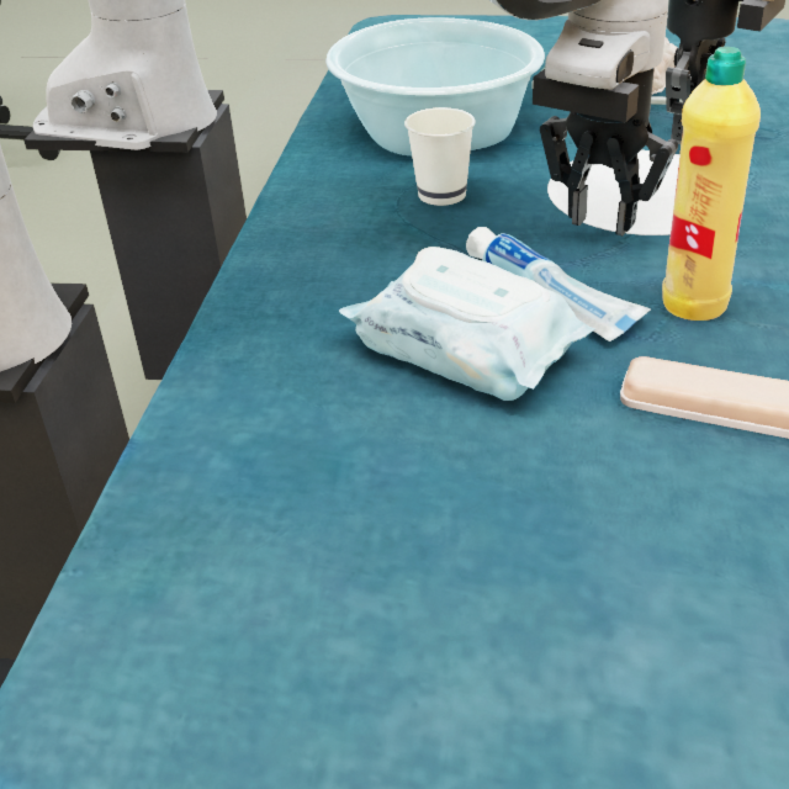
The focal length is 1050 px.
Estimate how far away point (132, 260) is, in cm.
138.7
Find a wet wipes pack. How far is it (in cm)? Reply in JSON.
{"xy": [488, 303], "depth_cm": 85.2}
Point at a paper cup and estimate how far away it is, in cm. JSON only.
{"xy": [445, 168], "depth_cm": 110.9}
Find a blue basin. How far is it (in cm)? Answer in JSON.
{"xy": [482, 73], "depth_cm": 135.7}
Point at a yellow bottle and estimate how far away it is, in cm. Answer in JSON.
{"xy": [709, 208], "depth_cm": 87.9}
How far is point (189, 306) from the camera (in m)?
1.42
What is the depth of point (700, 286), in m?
0.92
